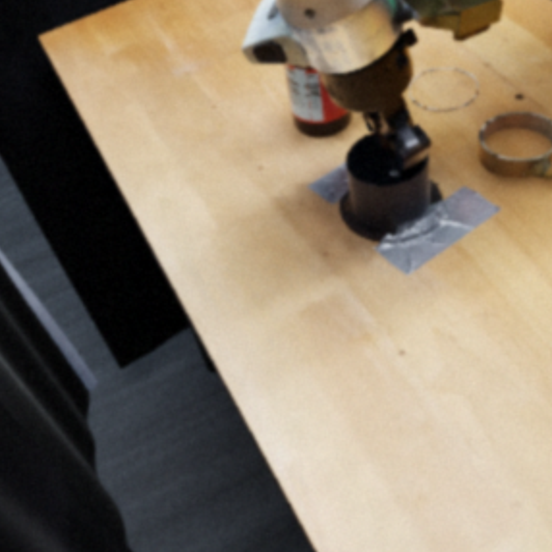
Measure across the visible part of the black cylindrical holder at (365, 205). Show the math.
True span ≈ 8.5 cm
Edges: (347, 178), (428, 207)
Span in pixels = √((428 − 347)² + (207 − 178)²) = 86 px
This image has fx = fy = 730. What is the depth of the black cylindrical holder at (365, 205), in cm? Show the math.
Distance = focal length × true span / span in pixels = 730 × 8.5 / 86 = 72.2 cm
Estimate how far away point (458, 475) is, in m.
0.570
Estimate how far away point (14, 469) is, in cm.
75.9
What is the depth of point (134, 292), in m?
1.525
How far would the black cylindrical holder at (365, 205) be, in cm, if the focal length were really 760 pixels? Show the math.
Distance = focal length × true span / span in pixels = 760 × 8.5 / 86 = 75.1 cm
